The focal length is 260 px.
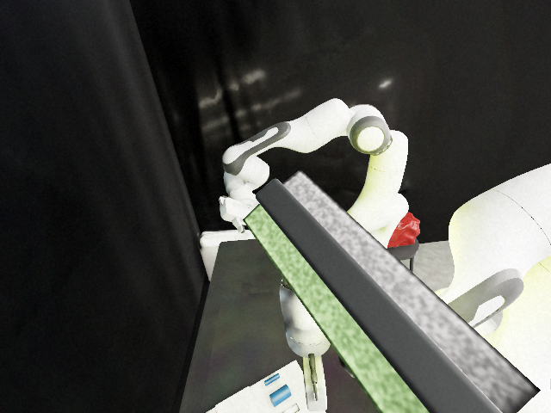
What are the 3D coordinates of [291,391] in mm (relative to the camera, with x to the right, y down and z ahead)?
(48, 555, 772)

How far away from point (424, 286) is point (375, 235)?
69.1 centimetres

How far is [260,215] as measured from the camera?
446 millimetres

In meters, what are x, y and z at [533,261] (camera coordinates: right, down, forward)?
(0.330, 0.071, 0.330)

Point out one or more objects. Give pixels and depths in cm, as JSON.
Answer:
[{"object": "light stand", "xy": [375, 316], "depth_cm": 28.8}, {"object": "large blue cylinder", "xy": [285, 392], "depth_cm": 74.4}]

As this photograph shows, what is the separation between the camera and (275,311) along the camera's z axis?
1.018 meters

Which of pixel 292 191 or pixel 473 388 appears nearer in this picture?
pixel 473 388

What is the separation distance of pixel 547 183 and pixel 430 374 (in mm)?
282

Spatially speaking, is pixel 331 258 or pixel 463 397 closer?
pixel 463 397

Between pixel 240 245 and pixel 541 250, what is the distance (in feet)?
3.907

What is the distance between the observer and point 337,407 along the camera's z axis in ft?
2.414

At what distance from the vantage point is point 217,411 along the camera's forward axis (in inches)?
28.83

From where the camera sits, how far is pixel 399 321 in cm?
27.8

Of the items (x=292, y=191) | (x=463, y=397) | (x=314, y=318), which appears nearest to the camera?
(x=463, y=397)

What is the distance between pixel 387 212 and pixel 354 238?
596mm

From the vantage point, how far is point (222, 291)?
112.8cm

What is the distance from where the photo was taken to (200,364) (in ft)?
2.848

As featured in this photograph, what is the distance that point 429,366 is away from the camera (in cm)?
25.3
